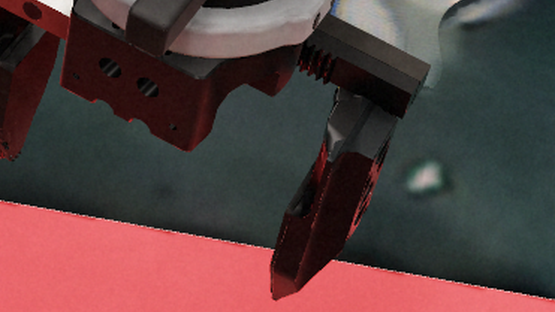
Can you tell how far point (223,199) is from the camera? Report lengths in meters. Digits only.
Answer:
0.678
Guess how far point (513,197) is from the lens. Report lengths in meters. Digits only.
Answer:
0.697
Not the pixel distance, the real one: how far is point (398,261) from point (380,293)? Report lengths in meters. Digits only.
Answer:
0.031
How far is point (364,176) from where the picture was taken? Report lengths in meters. Digits only.
Answer:
0.462
